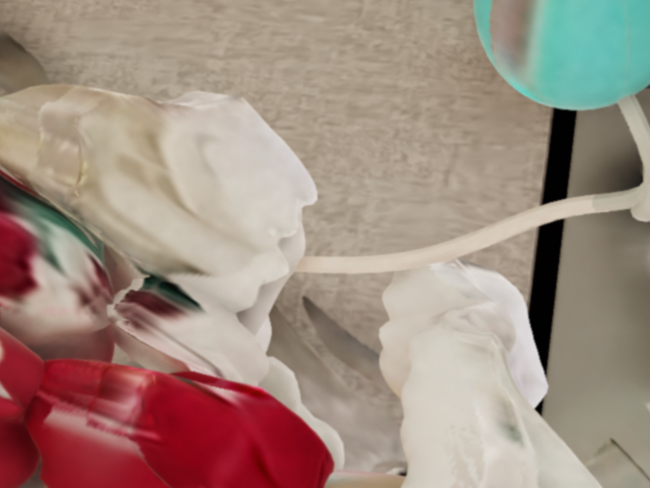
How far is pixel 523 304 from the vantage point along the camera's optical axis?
1.717 ft

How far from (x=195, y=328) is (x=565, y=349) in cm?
13.7

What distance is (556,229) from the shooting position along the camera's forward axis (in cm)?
67.0

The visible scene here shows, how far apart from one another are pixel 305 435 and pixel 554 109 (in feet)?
0.796

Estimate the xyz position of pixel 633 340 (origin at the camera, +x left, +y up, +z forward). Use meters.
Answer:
(-0.073, -0.023, 0.625)

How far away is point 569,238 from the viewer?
0.649 metres

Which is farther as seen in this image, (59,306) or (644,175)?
(59,306)

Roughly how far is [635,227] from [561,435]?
0.070m

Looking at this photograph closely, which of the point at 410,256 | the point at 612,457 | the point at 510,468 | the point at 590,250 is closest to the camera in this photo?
the point at 510,468

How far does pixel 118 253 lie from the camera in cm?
54.3

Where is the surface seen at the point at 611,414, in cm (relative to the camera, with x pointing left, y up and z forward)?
(-6.6, -3.9, 60.9)

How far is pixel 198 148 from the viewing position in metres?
0.544

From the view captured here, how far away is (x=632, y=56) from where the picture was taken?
459 millimetres

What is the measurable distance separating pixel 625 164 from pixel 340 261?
0.148m

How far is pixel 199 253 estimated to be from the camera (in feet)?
1.735

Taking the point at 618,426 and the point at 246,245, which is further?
the point at 618,426

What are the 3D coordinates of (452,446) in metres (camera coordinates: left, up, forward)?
(-0.023, -0.036, 0.468)

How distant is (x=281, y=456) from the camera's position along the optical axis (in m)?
0.475

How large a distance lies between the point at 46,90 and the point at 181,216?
5.1 centimetres

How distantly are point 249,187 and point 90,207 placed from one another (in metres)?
0.034

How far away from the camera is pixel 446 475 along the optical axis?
0.466 meters

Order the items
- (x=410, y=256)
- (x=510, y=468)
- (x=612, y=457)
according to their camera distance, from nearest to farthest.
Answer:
(x=510, y=468) < (x=410, y=256) < (x=612, y=457)
